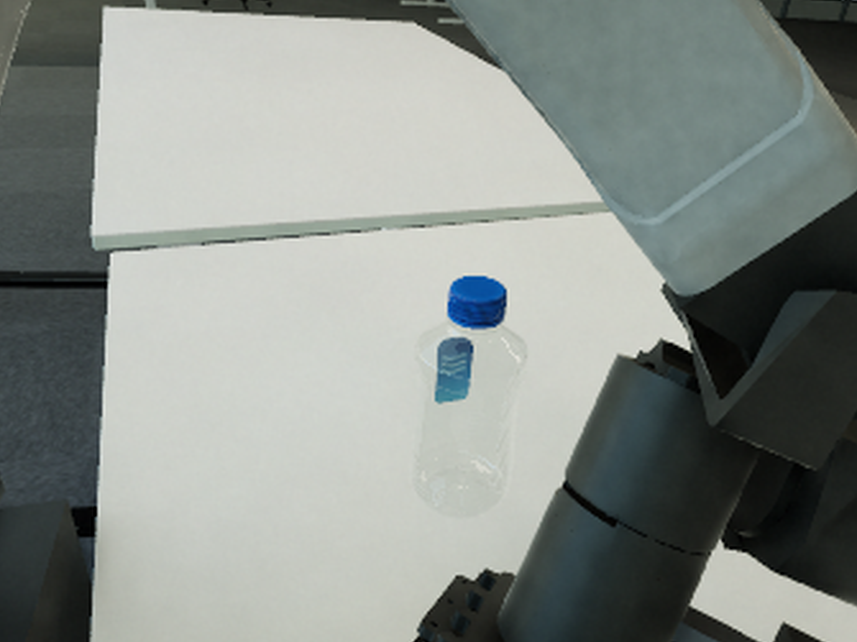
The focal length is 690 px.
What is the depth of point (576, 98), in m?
0.16
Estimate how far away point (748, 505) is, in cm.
24.1
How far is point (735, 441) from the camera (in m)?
0.21
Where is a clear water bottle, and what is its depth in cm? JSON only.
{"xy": [471, 405], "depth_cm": 36.9}
